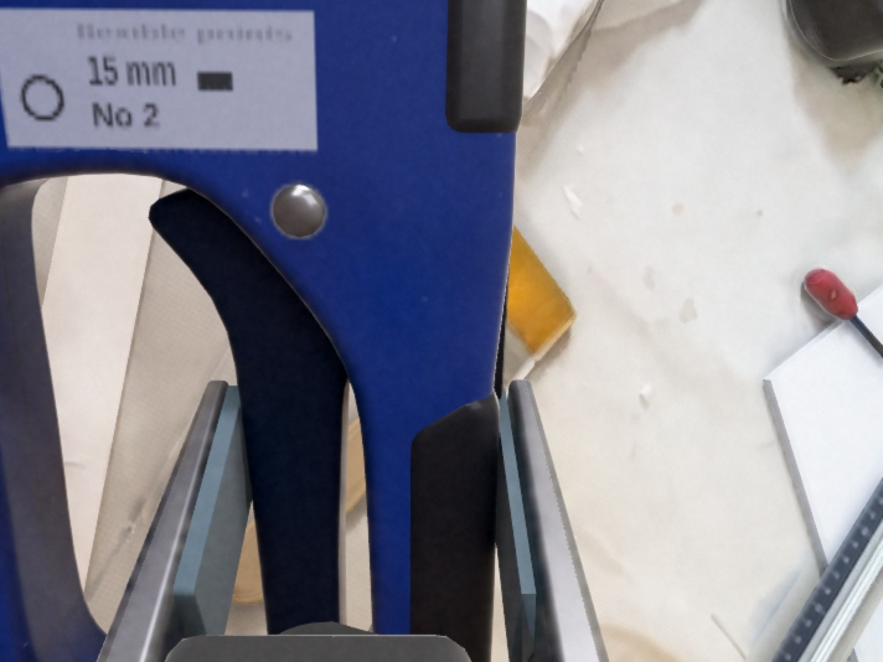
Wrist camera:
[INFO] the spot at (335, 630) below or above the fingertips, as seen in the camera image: Below
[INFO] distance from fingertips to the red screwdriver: 298 millimeters
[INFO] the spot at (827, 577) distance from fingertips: 324 millimeters
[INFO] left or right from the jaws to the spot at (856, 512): Right
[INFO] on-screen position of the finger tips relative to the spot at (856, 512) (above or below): Above
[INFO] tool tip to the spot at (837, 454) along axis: 155 millimeters
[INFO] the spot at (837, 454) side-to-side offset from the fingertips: Right 219 millimeters
